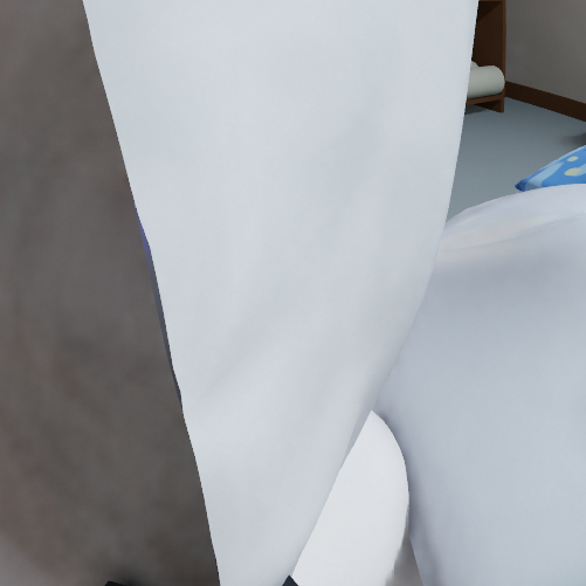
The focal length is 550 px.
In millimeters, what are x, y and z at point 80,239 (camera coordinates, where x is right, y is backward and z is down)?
(-19, -47, -5)

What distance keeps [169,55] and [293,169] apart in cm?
1.9

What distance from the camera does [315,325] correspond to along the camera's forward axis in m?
0.069

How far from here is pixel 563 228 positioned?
12.62 inches

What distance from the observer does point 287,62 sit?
5.2 centimetres

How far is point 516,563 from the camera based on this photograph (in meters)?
0.222

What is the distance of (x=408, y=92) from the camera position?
0.075m

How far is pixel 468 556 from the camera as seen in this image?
0.782ft

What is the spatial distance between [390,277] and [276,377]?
0.027m

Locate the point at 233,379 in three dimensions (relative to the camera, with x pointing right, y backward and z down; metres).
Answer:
(-0.006, -0.058, 0.009)

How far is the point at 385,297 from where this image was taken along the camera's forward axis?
81 mm

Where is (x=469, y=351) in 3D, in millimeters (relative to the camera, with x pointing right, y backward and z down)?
(111, -330, 36)

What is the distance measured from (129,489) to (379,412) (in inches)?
11.86

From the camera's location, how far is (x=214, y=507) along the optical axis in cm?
5.9

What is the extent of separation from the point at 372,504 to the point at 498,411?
88mm

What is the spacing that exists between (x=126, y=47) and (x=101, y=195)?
0.043 ft

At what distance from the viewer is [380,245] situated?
3.06 inches
